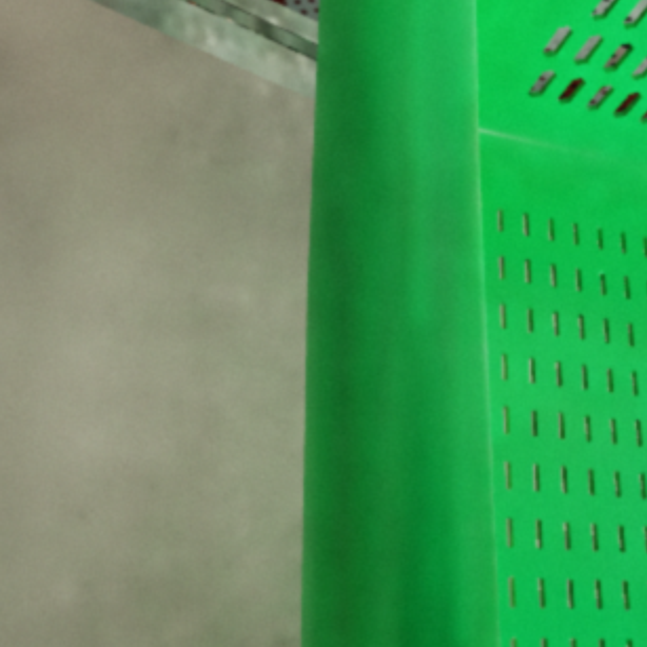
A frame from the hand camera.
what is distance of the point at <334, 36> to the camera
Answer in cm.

9.2 centimetres.

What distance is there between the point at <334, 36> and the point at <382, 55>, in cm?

0.7 centimetres.

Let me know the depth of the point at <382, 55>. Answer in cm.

8.7 centimetres.

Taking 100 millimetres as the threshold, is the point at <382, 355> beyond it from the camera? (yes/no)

No.

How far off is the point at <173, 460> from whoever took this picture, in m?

0.313 metres.

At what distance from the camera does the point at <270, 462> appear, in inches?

12.8 inches.

